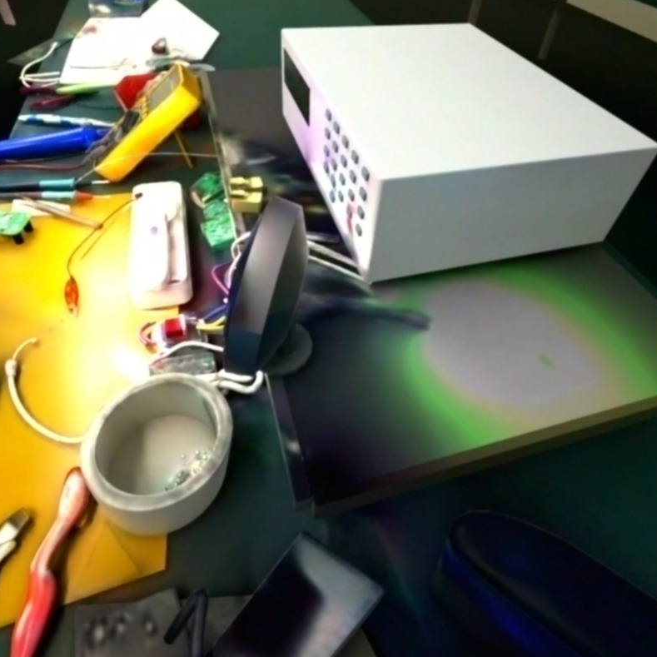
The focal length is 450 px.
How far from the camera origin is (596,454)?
414 millimetres

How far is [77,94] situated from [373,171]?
2.481 feet

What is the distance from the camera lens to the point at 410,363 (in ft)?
1.184

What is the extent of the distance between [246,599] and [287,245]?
24.1 cm

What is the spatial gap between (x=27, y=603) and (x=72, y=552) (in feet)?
0.120

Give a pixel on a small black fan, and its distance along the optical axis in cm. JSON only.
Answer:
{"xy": [265, 280], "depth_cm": 24.6}

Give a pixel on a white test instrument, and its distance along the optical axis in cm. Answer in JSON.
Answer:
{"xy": [534, 173], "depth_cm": 33.7}

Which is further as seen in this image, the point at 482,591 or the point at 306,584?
the point at 306,584

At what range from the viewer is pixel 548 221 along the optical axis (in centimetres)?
38.7

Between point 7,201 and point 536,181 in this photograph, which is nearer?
point 536,181

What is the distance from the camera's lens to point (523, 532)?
0.266 m

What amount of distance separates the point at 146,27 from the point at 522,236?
1114mm

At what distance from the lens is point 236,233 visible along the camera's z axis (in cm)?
44.5

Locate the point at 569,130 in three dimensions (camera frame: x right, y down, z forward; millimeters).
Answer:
(207, -173, 362)

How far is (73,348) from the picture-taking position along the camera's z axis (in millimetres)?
455

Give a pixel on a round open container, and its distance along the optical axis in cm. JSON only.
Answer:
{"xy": [132, 476], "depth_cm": 37.0}

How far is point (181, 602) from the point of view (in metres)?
0.326

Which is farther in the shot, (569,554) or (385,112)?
(385,112)

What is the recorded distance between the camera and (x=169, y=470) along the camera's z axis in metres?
0.375

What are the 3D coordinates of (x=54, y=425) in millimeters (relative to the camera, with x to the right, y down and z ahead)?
(-234, 77, 406)
